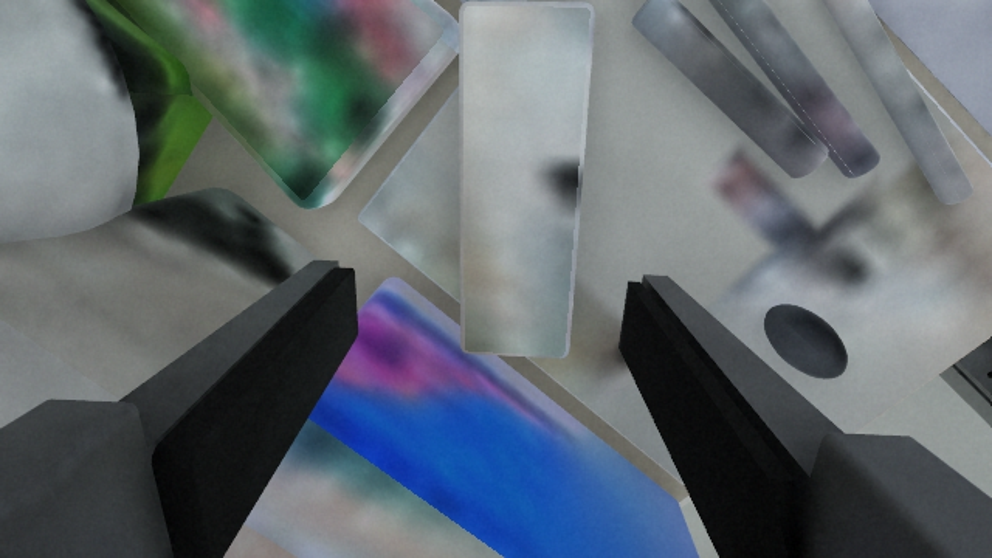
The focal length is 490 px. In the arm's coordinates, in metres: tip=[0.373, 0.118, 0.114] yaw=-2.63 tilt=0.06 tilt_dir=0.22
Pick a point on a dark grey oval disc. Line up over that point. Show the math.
Dark grey oval disc: at (816, 341)
Spot straight below the gripper: (506, 220)
Error right in the image ≈ 0.099 m
Error up in the image ≈ -0.032 m
Image right, in the arm's axes = (cos(yaw), sin(yaw)) = (cos(-2.63), sin(-2.63)) = (-0.872, -0.490)
Image up, in the arm's axes = (-sin(yaw), cos(yaw)) = (0.490, -0.872)
Move = error right * image right + error up * image up = 0.099 * (-0.872, -0.490) + (-0.032) * (0.490, -0.872) = (-0.102, -0.021) m
Target = tip + move = (0.373, 0.118) + (-0.102, -0.021) = (0.271, 0.097) m
Distance to move = sqrt((-0.102)^2 + (-0.021)^2) = 0.104 m
Lined up before the move (within 0.02 m)? 0.104 >= 0.02, so no
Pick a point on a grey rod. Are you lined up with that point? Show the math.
Grey rod: at (893, 76)
Spot straight below the gripper: (506, 220)
Error right in the image ≈ 0.103 m
Error up in the image ≈ 0.045 m
Image right, in the arm's axes = (cos(yaw), sin(yaw)) = (cos(-2.63), sin(-2.63)) = (-0.872, -0.490)
Image up, in the arm's axes = (-sin(yaw), cos(yaw)) = (0.490, -0.872)
Move = error right * image right + error up * image up = 0.103 * (-0.872, -0.490) + 0.045 * (0.490, -0.872) = (-0.068, -0.090) m
Target = tip + move = (0.373, 0.118) + (-0.068, -0.090) = (0.305, 0.028) m
Distance to move = sqrt((-0.068)^2 + (-0.090)^2) = 0.113 m
Lined up (within 0.02 m)? 0.113 >= 0.02, so no
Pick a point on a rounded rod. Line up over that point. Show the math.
Rounded rod: at (794, 86)
Spot straight below the gripper: (506, 220)
Error right in the image ≈ 0.077 m
Error up in the image ≈ 0.042 m
Image right, in the arm's axes = (cos(yaw), sin(yaw)) = (cos(-2.63), sin(-2.63)) = (-0.872, -0.490)
Image up, in the arm's axes = (-sin(yaw), cos(yaw)) = (0.490, -0.872)
Move = error right * image right + error up * image up = 0.077 * (-0.872, -0.490) + 0.042 * (0.490, -0.872) = (-0.047, -0.074) m
Target = tip + move = (0.373, 0.118) + (-0.047, -0.074) = (0.326, 0.044) m
Distance to move = sqrt((-0.047)^2 + (-0.074)^2) = 0.088 m
Lined up before the move (within 0.02 m)? 0.088 >= 0.02, so no
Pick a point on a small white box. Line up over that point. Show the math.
Small white box: at (547, 75)
Spot straight below the gripper: (506, 220)
Error right in the image ≈ 0.009 m
Error up in the image ≈ 0.041 m
Image right, in the arm's axes = (cos(yaw), sin(yaw)) = (cos(-2.63), sin(-2.63)) = (-0.872, -0.490)
Image up, in the arm's axes = (-sin(yaw), cos(yaw)) = (0.490, -0.872)
Move = error right * image right + error up * image up = 0.009 * (-0.872, -0.490) + 0.041 * (0.490, -0.872) = (0.012, -0.040) m
Target = tip + move = (0.373, 0.118) + (0.012, -0.040) = (0.385, 0.078) m
Distance to move = sqrt(0.012^2 + (-0.040)^2) = 0.042 m
Lined up before the move (within 0.02 m)? 0.042 >= 0.02, so no
